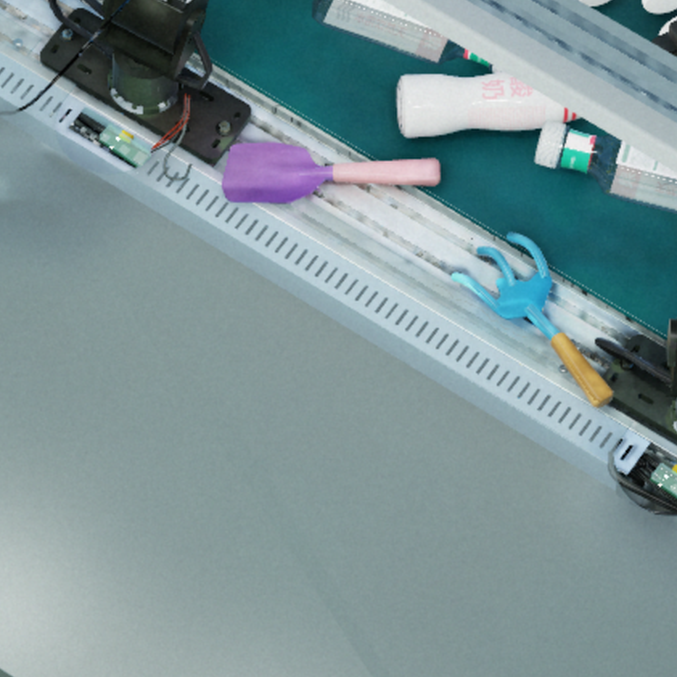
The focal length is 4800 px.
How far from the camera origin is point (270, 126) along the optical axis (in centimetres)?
447.0

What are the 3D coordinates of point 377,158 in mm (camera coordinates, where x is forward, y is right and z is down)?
(4456, 36, -167)

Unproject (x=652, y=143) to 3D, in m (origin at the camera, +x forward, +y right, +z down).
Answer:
(3.384, 0.221, -0.137)

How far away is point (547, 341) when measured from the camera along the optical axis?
4.375 m

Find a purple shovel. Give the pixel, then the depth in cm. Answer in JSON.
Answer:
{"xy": [269, 182], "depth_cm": 442.7}

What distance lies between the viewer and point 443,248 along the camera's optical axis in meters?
4.415

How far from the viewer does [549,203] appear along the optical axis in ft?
14.567

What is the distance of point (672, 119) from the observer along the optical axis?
3.373 m

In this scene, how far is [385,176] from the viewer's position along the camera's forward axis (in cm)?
443.0

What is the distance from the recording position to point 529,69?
11.172ft

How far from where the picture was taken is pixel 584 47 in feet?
11.049

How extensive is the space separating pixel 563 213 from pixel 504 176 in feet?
0.218

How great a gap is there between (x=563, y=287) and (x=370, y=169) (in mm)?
208

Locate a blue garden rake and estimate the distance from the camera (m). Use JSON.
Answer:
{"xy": [531, 298], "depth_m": 4.373}

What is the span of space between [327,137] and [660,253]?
32.9 cm

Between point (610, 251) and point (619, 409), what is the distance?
15.7 centimetres
